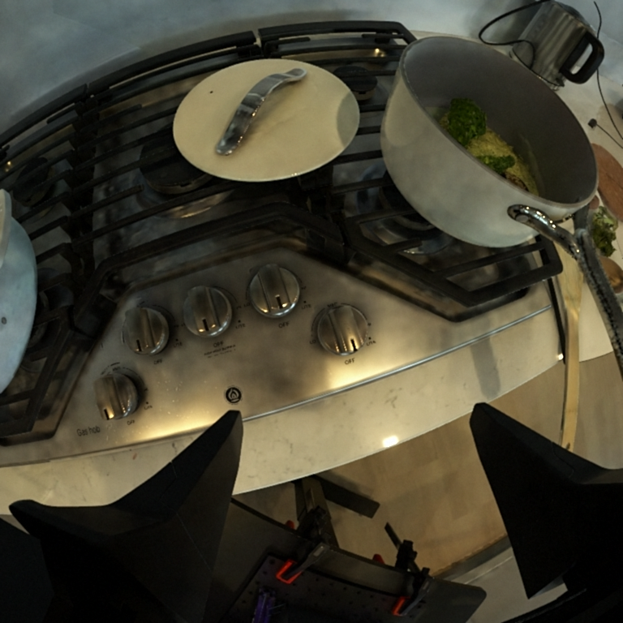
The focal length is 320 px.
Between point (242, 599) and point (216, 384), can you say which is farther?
point (242, 599)

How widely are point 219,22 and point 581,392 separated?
204.9 centimetres

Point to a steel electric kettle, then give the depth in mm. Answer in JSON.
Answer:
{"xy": [555, 67], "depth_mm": 378}

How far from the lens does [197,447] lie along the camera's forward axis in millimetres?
81

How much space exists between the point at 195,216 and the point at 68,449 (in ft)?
0.98

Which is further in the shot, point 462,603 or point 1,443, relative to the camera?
point 462,603

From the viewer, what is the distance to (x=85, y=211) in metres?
0.27

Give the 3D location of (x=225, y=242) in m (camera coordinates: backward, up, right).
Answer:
(-0.334, 0.075, -0.093)

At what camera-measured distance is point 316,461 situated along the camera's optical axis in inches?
10.87

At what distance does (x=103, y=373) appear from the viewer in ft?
0.88

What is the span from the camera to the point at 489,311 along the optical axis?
0.31 metres

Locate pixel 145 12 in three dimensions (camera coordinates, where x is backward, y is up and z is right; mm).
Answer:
(-276, 440, -244)

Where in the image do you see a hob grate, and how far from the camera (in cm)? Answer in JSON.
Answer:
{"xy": [90, 321], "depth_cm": 26.5}

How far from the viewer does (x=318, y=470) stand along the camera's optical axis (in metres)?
0.27

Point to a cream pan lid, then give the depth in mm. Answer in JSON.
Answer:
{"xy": [243, 120], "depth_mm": 264}

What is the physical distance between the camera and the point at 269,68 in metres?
0.30

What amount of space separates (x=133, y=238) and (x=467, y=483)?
147.4cm

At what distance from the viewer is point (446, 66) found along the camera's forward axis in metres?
0.24

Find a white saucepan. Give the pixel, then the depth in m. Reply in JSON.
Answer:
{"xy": [487, 203], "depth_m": 0.192}

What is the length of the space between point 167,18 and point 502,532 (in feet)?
6.75

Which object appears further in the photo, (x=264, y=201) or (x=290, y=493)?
(x=290, y=493)
